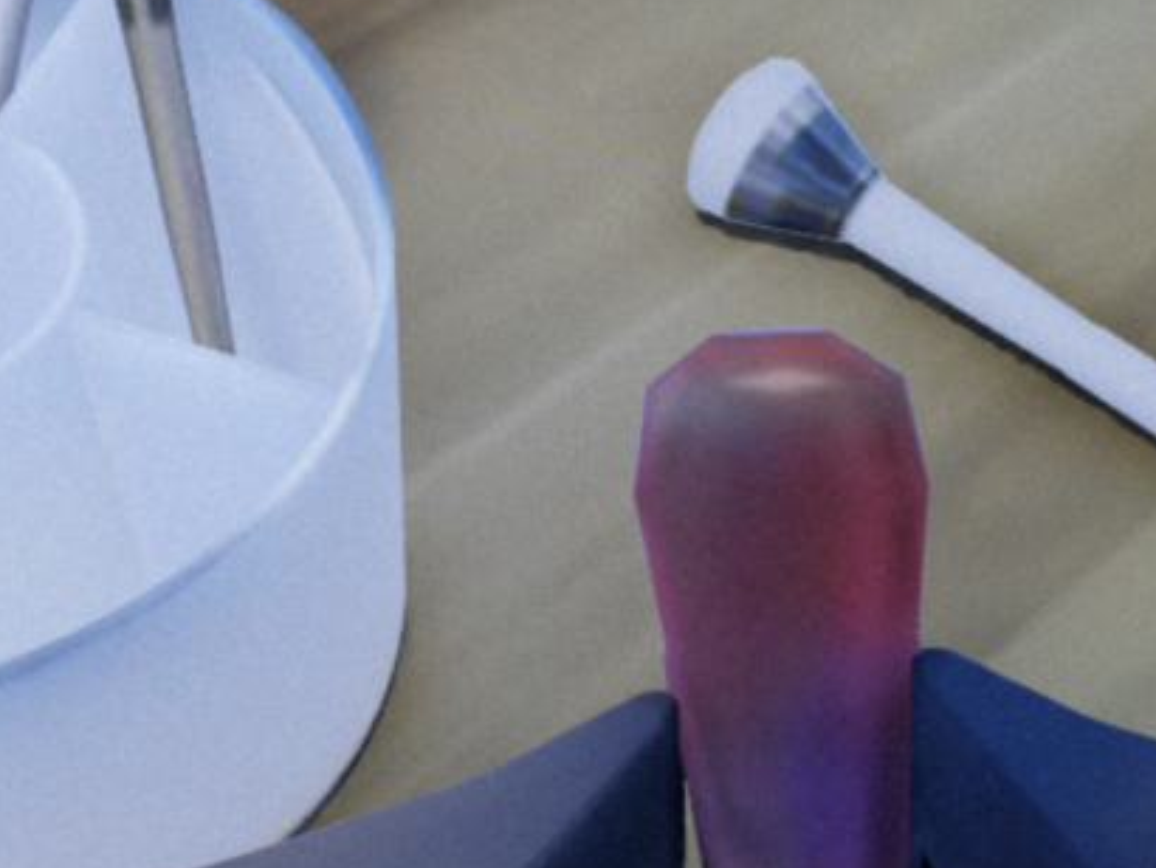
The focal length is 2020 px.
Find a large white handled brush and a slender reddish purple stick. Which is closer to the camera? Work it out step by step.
Large white handled brush: pixel (799, 173), depth: about 38.2 cm
Slender reddish purple stick: pixel (762, 559), depth: about 12.2 cm
Depths: 12.2 < 38.2
Answer: slender reddish purple stick
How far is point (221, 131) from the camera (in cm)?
31.7
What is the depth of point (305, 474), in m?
0.242
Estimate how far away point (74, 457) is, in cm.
27.1
